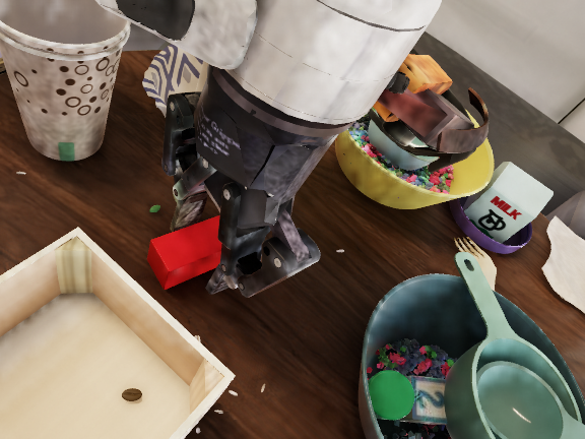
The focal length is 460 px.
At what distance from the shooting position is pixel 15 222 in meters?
0.325

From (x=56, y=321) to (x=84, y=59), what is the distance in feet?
0.557

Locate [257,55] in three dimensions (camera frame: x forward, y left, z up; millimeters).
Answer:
(173, 13, 62)

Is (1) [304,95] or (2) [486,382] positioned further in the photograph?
(2) [486,382]

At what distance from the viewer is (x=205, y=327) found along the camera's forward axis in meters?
0.331

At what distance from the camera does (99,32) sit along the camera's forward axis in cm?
34.5

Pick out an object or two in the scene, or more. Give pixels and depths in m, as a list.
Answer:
- patterned white cup (54,85): 0.298 m
- red block (179,247): 0.328 m
- yellow bowl (374,178): 0.421 m

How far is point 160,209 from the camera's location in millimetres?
375

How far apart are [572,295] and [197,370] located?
1.337 feet

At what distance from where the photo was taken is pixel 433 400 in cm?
32.1

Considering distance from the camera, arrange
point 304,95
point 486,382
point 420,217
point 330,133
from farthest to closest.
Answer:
point 420,217 → point 486,382 → point 330,133 → point 304,95

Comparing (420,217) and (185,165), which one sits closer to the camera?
(185,165)

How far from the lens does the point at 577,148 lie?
1333mm

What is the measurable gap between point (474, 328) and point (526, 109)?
1.198m

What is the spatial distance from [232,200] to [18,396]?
0.561 feet

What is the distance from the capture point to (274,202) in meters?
0.245

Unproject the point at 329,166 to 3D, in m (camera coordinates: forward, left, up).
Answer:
(0.478, -0.038, 0.056)

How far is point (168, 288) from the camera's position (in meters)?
0.336
